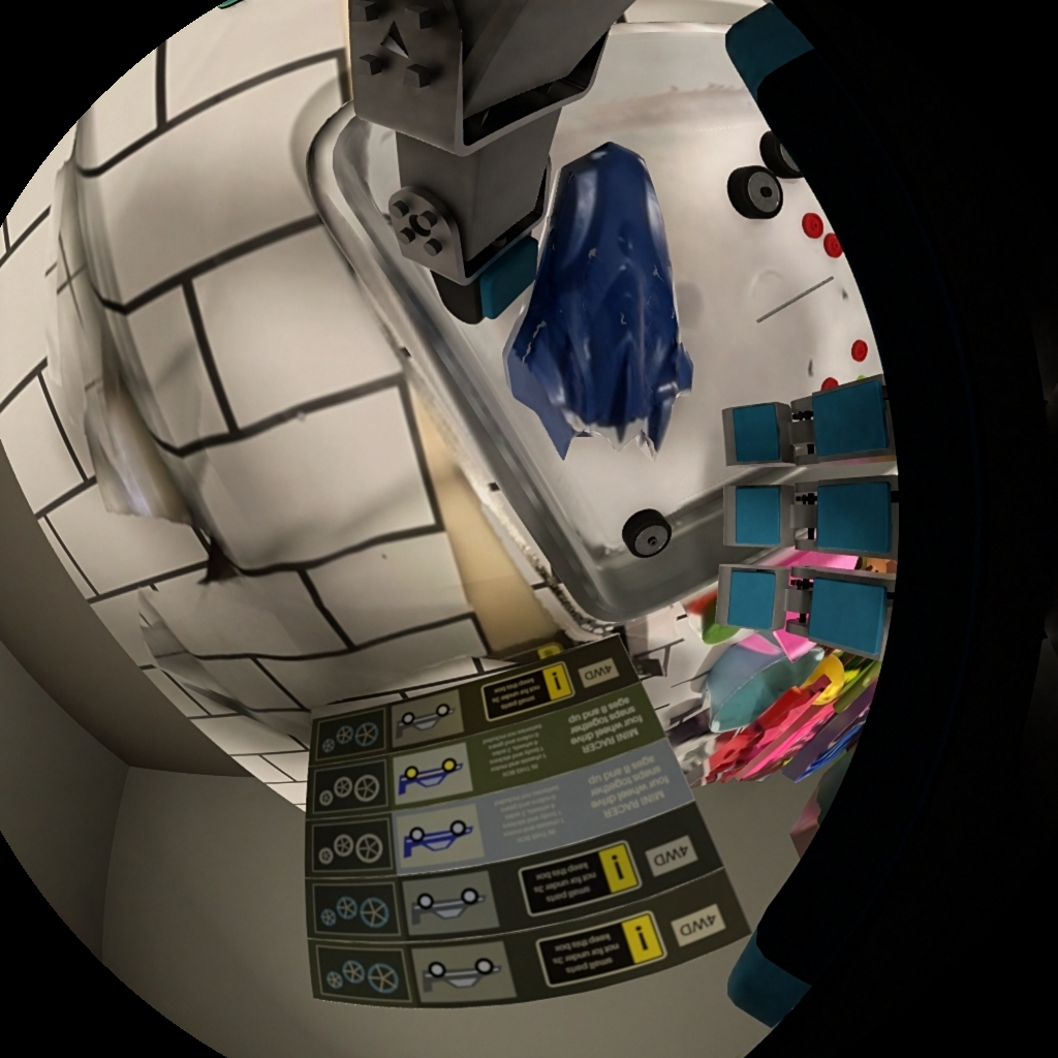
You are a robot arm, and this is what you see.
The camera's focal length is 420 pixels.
Q: Give me the range from the camera to the kit box at <368, 966>. Answer in centimetres. Just the number.
A: 12.0
Q: How much is the width of the wheel at <640, 539>? Answer in centimetres. Just the number.
A: 2.4
Q: Between the black wheel at <754, 192> and the blue car body shell at <623, 311>, how far is it? Answer in centimetres. Just the number.
A: 8.5
Q: What's the distance to the wheel at <640, 539> from the camera position? Answer in centimetres. Just the number.
A: 20.3
Q: How far away from the viewer does the blue car body shell sit? Answer in centimetres. Just the number.
A: 12.8
